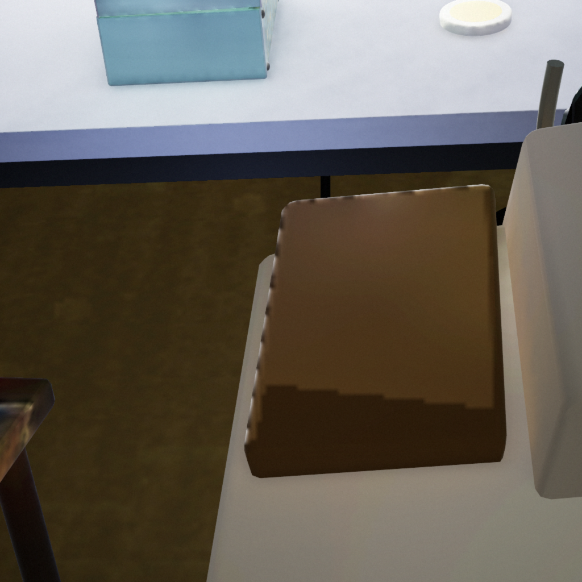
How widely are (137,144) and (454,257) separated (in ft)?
2.003

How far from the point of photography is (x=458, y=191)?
1.186 feet

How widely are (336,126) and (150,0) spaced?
16.6cm

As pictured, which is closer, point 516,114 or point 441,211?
point 441,211

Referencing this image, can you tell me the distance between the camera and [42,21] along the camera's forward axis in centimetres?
108.4

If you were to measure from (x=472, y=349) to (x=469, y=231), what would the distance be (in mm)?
47

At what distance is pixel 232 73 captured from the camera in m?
0.959

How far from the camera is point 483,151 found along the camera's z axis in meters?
0.954

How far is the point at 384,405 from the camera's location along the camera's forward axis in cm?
30.2

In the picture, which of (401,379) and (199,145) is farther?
(199,145)

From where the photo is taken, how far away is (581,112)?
607 mm

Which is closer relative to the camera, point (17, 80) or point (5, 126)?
point (5, 126)

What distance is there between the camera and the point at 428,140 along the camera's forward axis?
0.907 metres

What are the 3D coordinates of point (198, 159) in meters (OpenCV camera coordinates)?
(-0.070, -0.100, 0.973)

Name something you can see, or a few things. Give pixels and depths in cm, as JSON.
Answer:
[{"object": "brown rectangular block", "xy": [378, 391], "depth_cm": 30.6}]

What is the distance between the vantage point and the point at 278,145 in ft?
3.006

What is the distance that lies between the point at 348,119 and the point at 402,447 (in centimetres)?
62.6

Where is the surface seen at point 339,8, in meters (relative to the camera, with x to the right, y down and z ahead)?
(0.040, -0.234, 1.059)
